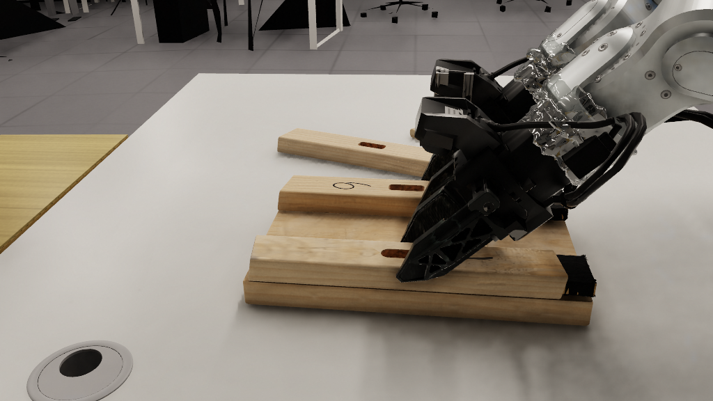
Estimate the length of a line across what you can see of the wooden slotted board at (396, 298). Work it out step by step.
Actual size ≈ 23.5 cm
Endpoints: (243, 286), (591, 314)
Size in the image = √((591 - 243)² + (314 - 286)²) = 349 px
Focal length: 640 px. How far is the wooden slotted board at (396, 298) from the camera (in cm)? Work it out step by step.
Distance from the camera = focal length · actual size / size in the image = 640 · 23.5 / 349 = 43.1 cm
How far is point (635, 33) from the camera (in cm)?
36.0
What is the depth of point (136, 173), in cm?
66.8
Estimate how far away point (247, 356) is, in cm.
40.7
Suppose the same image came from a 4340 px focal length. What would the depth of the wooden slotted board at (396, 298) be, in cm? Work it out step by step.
Distance from the camera = focal length · actual size / size in the image = 4340 · 23.5 / 349 = 292.2 cm
